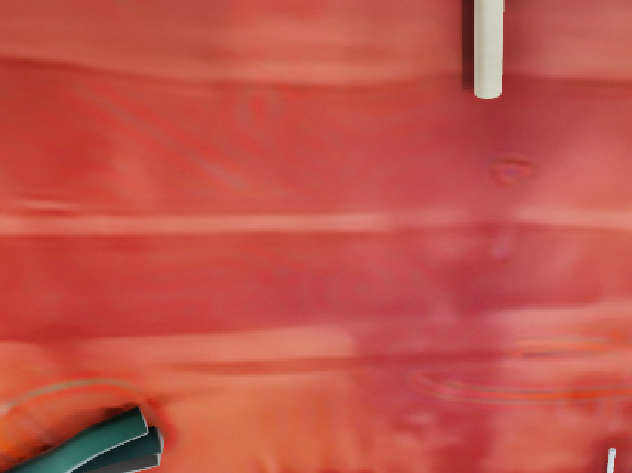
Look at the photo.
The white rod located at (483, 68) lies at roughly 153 mm from the camera.
The real-world distance between the white rod located at (483, 68) and the surface at (567, 364) is approximately 87 mm.
The image puts the surface at (472, 365) at a depth of 203 mm.
